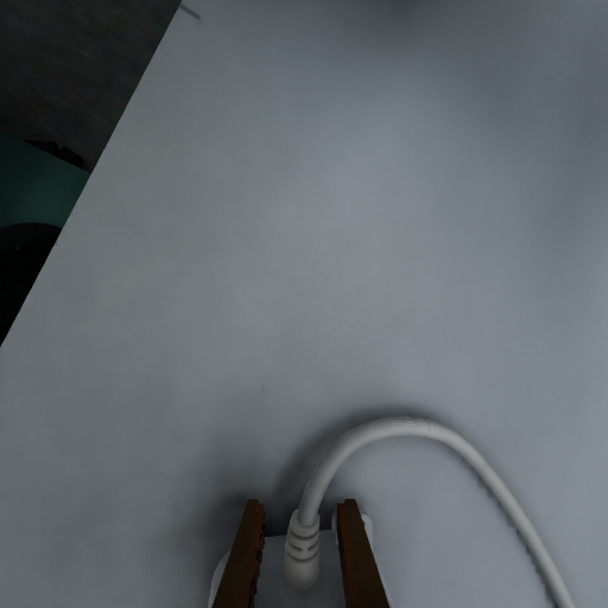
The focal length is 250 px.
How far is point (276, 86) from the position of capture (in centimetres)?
10.8

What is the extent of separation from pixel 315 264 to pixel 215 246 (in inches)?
1.67

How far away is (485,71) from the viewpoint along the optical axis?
0.403ft

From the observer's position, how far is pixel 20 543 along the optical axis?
0.094 meters

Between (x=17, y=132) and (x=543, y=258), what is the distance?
118.7cm

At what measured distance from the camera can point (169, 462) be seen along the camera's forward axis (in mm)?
102

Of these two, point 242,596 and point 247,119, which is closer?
point 242,596

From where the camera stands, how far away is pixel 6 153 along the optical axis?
19.51 inches

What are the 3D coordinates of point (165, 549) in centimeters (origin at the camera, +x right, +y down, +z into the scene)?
(-5.6, 9.9, 10.2)

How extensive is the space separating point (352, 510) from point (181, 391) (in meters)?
0.079

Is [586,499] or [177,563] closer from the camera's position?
[177,563]

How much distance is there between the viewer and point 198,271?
0.103 metres

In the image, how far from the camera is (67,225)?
9.6cm

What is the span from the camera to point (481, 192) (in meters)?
0.122

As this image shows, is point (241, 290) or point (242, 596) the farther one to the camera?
point (241, 290)

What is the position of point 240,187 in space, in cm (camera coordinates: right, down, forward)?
(-2.7, -4.9, 10.6)

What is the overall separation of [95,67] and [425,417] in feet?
3.862
